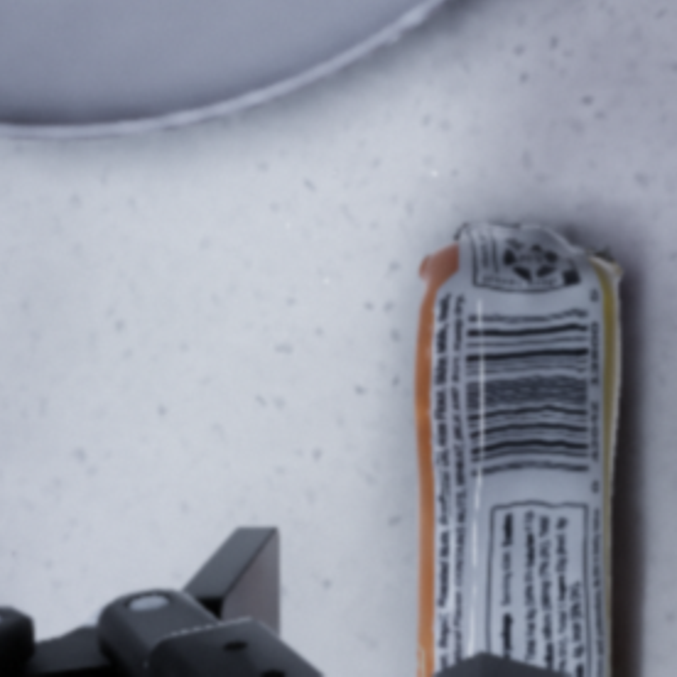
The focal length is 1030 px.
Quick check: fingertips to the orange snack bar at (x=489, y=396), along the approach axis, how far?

2.7 cm.

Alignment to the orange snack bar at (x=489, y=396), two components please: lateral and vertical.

Left: 0.3 cm and up: 2.6 cm.

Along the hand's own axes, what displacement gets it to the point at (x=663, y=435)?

Right: 3.6 cm, up: 1.3 cm and forward: 5.2 cm.

